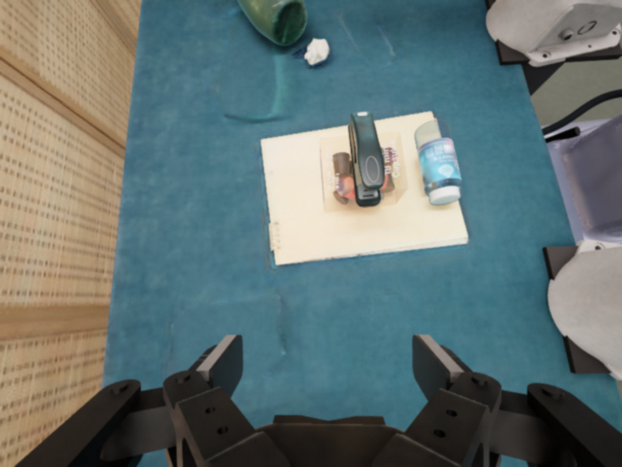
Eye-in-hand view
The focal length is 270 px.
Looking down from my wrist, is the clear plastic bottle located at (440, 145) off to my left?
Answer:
No
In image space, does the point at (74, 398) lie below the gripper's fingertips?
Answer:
Yes
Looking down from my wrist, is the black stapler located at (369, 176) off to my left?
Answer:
No
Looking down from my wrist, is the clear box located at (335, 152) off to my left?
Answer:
No
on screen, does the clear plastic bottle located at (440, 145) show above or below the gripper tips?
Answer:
Above
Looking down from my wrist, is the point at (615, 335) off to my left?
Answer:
No
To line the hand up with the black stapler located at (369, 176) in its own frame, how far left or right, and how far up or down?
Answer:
5.1 cm to the right and 12.0 cm up
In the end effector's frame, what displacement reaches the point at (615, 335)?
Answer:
33.9 cm to the right, 6.4 cm down and 19.0 cm forward
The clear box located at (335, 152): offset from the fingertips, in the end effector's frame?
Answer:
1.5 cm to the right, 16.4 cm up and 24.4 cm forward
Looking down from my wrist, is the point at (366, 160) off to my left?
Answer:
No
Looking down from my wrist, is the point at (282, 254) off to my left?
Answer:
Yes
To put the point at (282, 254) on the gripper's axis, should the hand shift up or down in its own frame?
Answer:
Up
